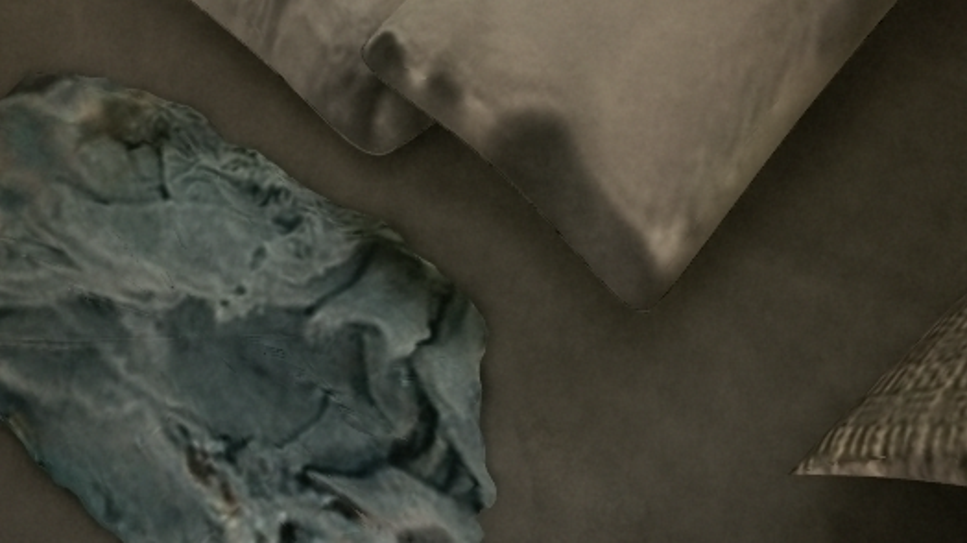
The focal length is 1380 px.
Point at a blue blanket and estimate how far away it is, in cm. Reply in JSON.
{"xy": [334, 375], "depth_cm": 133.5}
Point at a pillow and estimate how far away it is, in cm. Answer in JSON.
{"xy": [659, 82], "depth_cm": 121.9}
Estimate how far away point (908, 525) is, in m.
1.232
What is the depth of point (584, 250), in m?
1.252
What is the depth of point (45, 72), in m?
1.486
